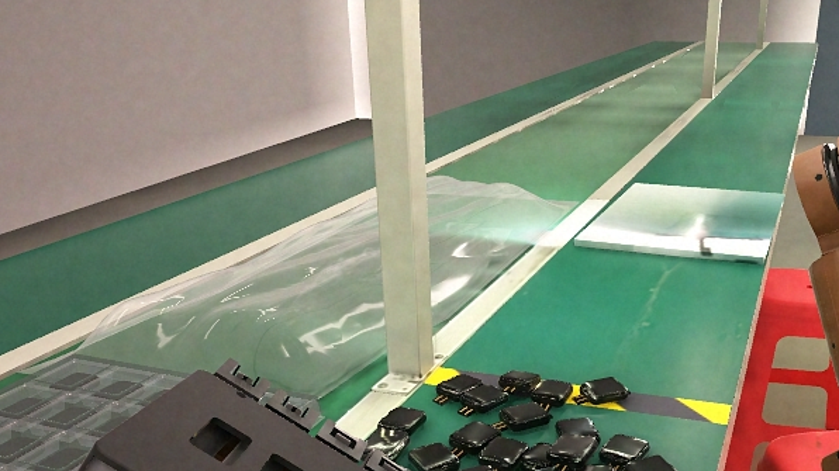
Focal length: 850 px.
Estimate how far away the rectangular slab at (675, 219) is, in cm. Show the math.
Real span ~ 28.2 cm
Edge pixels: (602, 212), (774, 229)
Apparent span = sqrt((774 - 602)**2 + (229 - 212)**2) = 173 px
Distance = focal length * real span / apparent span = 850 * 28.2 / 173 = 138.6 cm
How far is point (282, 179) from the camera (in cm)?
178.5
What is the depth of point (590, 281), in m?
1.154
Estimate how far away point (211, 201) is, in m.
1.603
